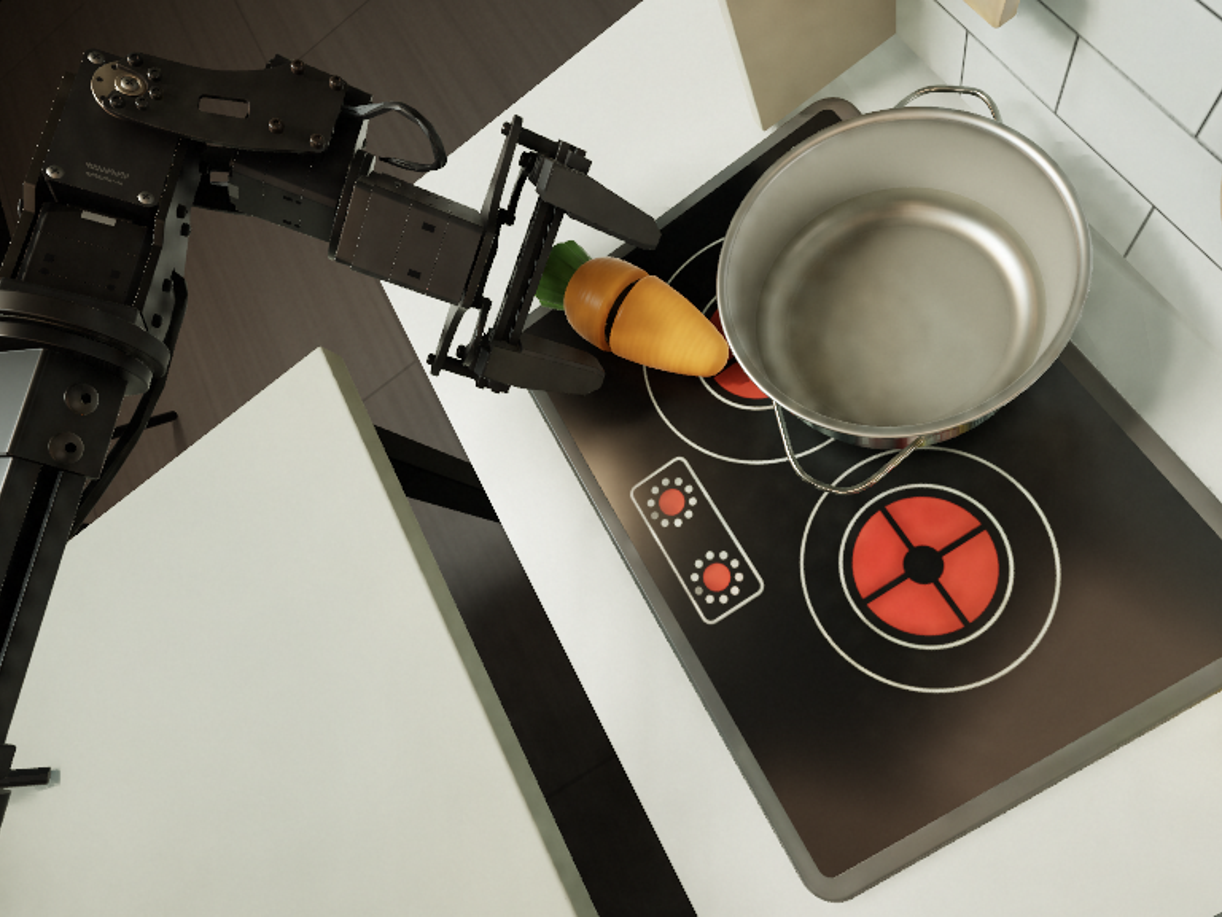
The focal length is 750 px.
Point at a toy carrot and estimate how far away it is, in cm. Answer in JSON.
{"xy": [667, 341], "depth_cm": 30.1}
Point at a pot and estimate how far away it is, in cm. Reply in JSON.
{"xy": [893, 280], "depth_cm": 30.6}
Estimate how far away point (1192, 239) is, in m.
0.245
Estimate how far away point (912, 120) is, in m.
0.266
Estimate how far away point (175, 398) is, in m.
1.207
